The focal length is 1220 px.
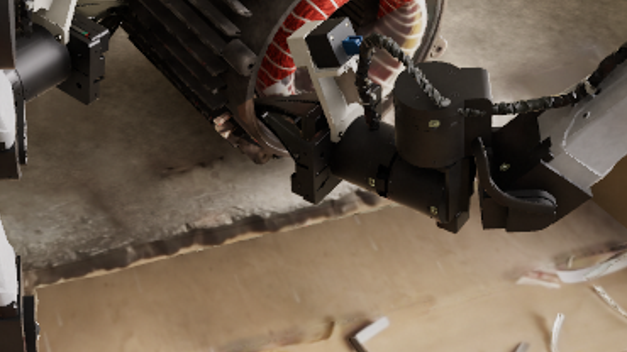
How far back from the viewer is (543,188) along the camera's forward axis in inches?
37.09

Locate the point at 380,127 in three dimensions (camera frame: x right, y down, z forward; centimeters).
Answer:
(5.3, -3.9, 98.9)

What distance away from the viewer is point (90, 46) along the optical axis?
0.997 m

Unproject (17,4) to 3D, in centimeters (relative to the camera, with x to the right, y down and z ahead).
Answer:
(-25.0, -14.6, 102.7)

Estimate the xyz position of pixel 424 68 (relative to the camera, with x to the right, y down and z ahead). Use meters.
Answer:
(0.083, -0.080, 0.928)

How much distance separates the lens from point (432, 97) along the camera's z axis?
0.887 metres

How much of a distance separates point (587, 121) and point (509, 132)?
0.259 feet

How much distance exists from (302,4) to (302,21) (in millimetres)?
15

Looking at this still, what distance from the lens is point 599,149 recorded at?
92.2cm

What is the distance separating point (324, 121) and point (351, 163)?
45 millimetres

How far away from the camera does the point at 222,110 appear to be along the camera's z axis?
1069 millimetres

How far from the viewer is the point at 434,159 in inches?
36.51

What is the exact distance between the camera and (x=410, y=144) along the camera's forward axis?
924 mm

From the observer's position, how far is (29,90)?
39.01 inches

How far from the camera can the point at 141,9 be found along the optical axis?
3.626ft
